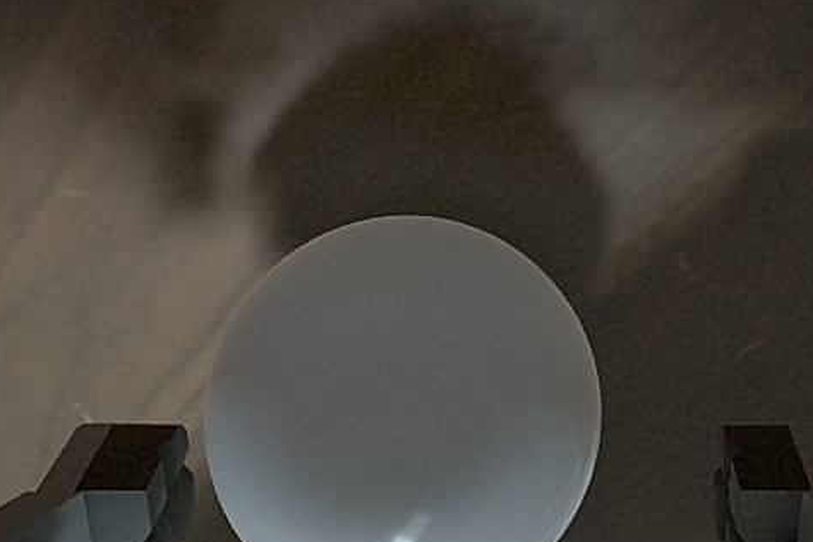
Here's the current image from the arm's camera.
[request] Estimate the straight-line distance from the gripper tips to the spot at (16,112). (in centimeters) No need to be exact.
[reply] 9 cm
[request] How far off is the spot at (599,213) from the fingertips in each gripper direction in centimeters? No need to be exact.
[reply] right by 2 cm; up by 3 cm; forward by 3 cm
